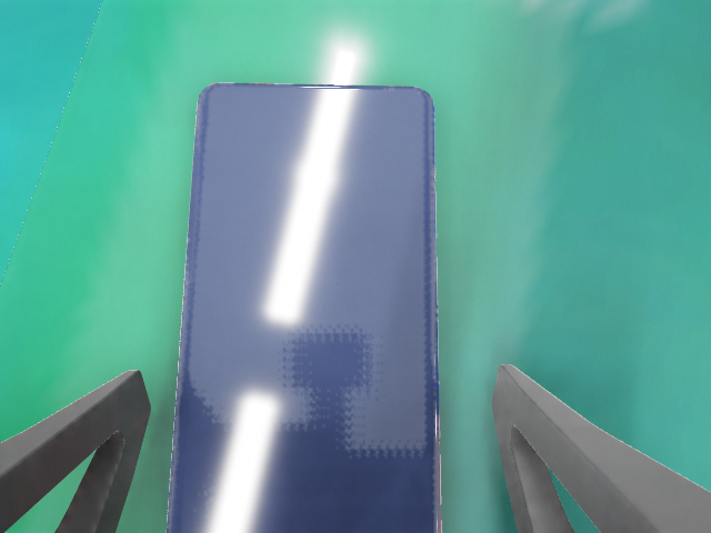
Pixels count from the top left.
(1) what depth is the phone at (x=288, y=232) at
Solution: About 142 mm.
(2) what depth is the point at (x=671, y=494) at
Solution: About 68 mm.
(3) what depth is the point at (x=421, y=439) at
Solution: About 132 mm.
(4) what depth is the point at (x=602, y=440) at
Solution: About 83 mm.
